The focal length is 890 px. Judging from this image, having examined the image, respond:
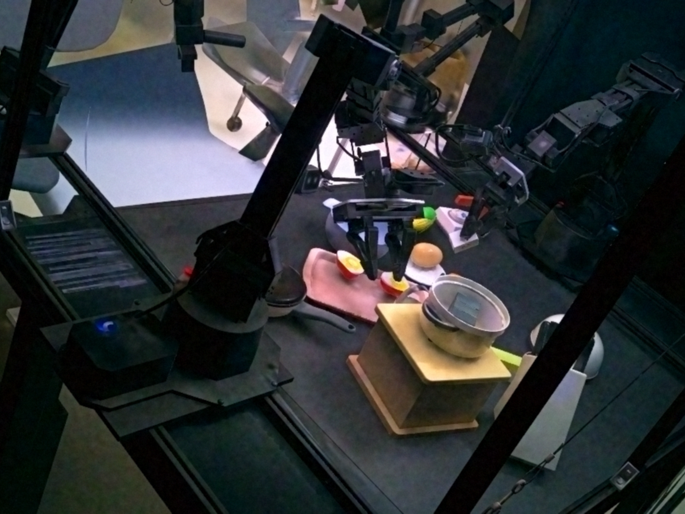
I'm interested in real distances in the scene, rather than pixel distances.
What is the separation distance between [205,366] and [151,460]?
134mm

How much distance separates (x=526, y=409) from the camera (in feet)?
2.17

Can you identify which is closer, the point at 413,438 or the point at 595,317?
the point at 595,317

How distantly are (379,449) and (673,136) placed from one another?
1.08 metres

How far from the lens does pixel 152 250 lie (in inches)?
51.94

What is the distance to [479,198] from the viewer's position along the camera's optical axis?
129.3 cm

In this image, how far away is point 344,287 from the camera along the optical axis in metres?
1.43

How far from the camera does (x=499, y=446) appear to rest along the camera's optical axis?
68.4 cm

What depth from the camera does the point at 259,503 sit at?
1.01 m

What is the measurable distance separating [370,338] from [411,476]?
205 millimetres

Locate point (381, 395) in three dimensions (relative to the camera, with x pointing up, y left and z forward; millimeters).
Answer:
(-190, -54, 1225)

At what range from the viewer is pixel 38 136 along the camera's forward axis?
1369mm

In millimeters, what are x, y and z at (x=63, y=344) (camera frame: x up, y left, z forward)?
(-103, 328, 1046)

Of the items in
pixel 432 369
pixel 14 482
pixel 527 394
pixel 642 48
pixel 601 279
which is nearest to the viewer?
pixel 601 279

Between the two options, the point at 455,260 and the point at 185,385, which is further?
the point at 455,260

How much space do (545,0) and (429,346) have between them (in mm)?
1114

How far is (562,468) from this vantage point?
1.28 m
